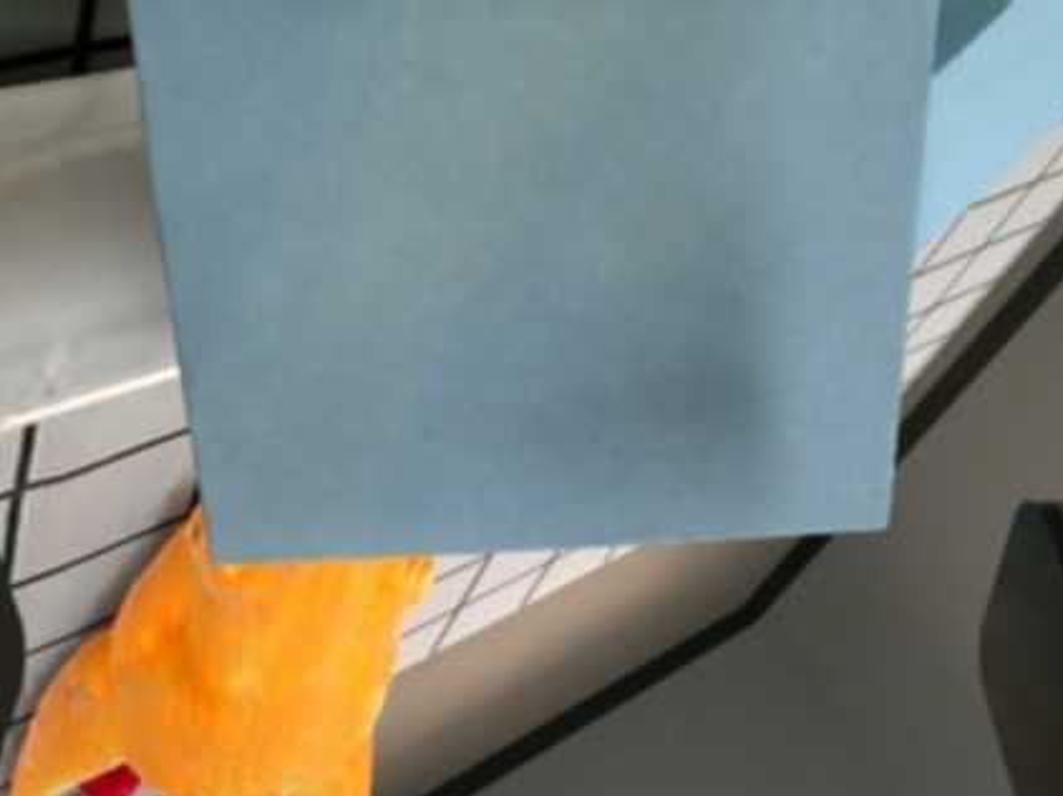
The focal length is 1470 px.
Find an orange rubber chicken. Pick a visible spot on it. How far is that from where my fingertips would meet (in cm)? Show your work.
Where the fingertips would meet: pixel (501, 525), depth ≈ 13.0 cm
Orange rubber chicken: pixel (280, 709), depth ≈ 34.5 cm
Forward = object depth - fingertip depth = 34.5 - 13.0 = 21.5 cm
Right of the fingertips ≈ -5.5 cm
Down from the fingertips ≈ 5.4 cm
Distance = √(forward² + right² + down²) = √(21.5² + (-5.5)² + 5.4²) = 22.8 cm
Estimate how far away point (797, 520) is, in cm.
15.0
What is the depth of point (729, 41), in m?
0.128
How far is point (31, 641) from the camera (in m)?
0.358
